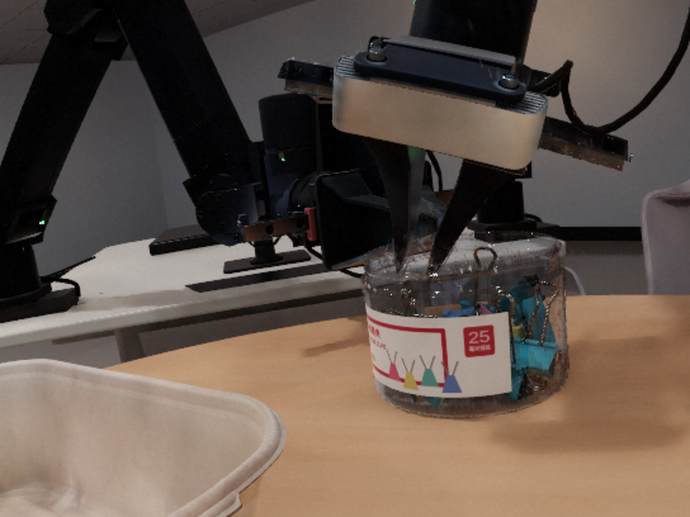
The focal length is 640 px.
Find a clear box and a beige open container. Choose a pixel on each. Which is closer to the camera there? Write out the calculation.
Clear box: at (457, 357), depth ≈ 26.9 cm
Beige open container: at (55, 510), depth ≈ 23.4 cm
Comparison: 23.4 < 26.9
Answer: beige open container
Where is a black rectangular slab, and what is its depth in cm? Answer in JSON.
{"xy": [171, 242], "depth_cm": 106.3}
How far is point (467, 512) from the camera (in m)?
0.205
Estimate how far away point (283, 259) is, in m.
0.801
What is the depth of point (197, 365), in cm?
41.3
